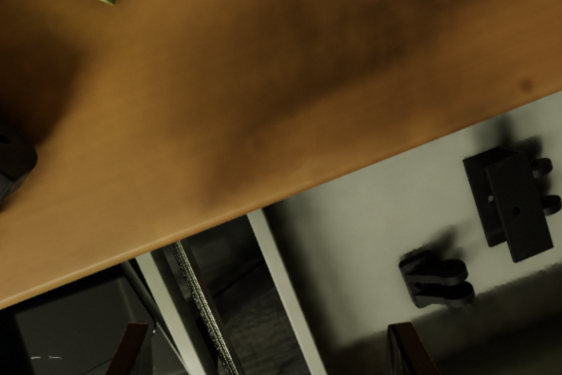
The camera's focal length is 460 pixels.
> how far forward must the claw go to be level with the point at (13, 344)
Report lengths in centimeters. Answer in JSON.
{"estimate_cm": 12}
> Should the end effector go left or right so it's aligned with the black bracket near (512, 185)? Answer in JSON.
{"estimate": "right"}
> Teleop check: in the wrist view, should I jog up or down to line up with the point at (13, 344), and how far? Report lengths in centimeters. Answer in JSON. Count up as positive.
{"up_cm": -10}
> Give the up/down error between the gripper's forward axis and the point at (439, 80), measured in the wrist camera view. Report lengths in centimeters. Answer in JSON. Use signs: + is up.
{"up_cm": 8}
> what's the side-to-side gap from the fingers to the point at (439, 80)
Report lengths in centimeters. Answer in JSON. Count right as positive.
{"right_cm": 7}
> How far forward is the black bracket near (512, 185), measured from the fingertips along where the gripper points? Report lengths in centimeters. Answer in JSON.
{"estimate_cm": 17}
> Still short of the point at (439, 80) after the jaws advance 12 centimeters straight ahead? Answer in JSON.
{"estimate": false}
